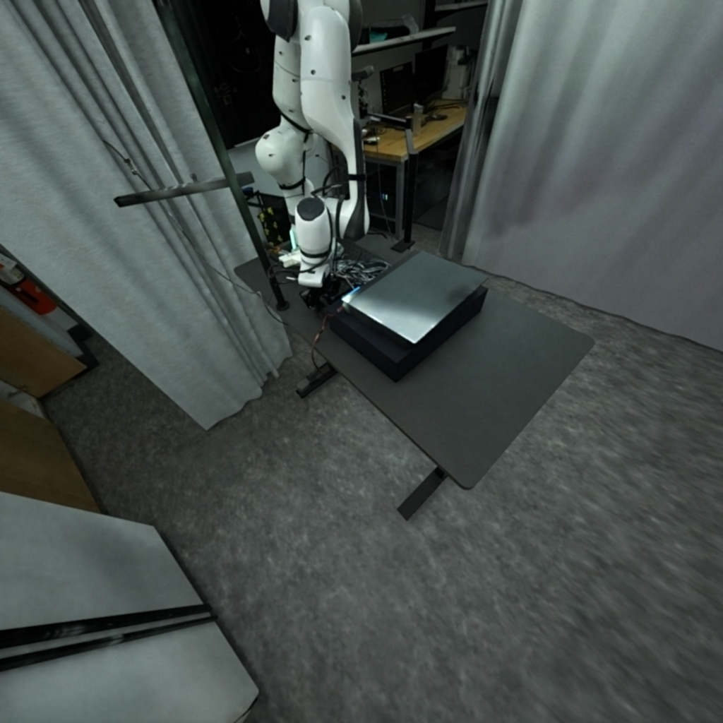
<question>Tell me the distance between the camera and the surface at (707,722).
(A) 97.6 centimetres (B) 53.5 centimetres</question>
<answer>A</answer>
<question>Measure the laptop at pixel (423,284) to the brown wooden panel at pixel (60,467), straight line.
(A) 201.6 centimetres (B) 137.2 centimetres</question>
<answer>A</answer>
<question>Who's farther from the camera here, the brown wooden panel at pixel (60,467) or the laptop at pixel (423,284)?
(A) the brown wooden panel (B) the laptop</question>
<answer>A</answer>
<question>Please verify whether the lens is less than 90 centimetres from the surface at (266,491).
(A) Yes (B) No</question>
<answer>B</answer>
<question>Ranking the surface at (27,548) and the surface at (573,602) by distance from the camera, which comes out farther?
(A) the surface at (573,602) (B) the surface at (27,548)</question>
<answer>A</answer>
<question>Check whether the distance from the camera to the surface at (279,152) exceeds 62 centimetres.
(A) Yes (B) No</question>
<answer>A</answer>
